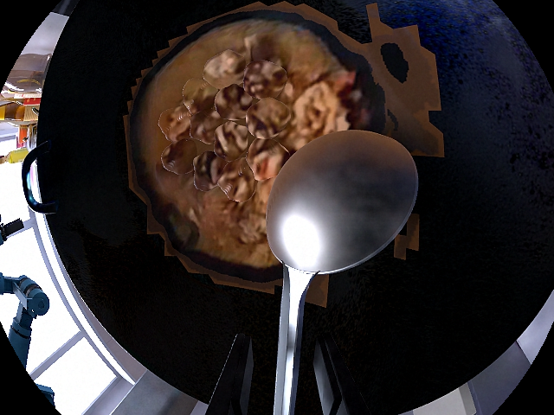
From the viewpoint of this photo, point (406, 55) is 0.079 meters away.
The distance from the camera to the long metal ladle at (312, 216) is 0.079 meters.
In the real scene, the long metal ladle at (312, 216) and point (422, 98) are separated by 0.095 meters, point to point.
Between point (457, 264) and point (413, 245), the one more in the foreground is point (457, 264).
Judging by eye, point (422, 98) is 0.084 meters from the camera.
